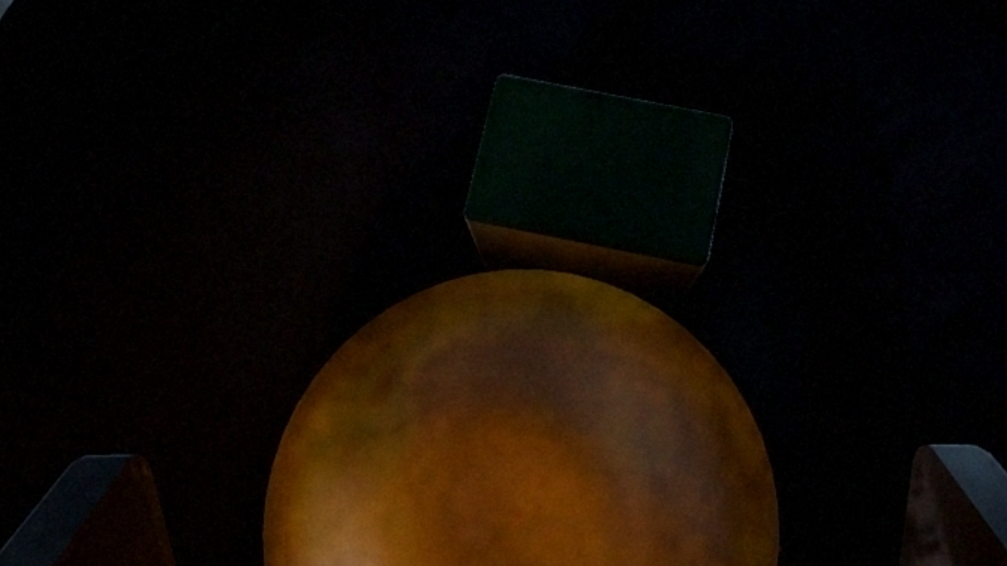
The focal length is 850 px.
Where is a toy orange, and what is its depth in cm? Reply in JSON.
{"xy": [489, 482], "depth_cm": 10.4}
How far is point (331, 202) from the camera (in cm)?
17.1
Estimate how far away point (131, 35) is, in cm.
13.3
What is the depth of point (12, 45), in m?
0.12
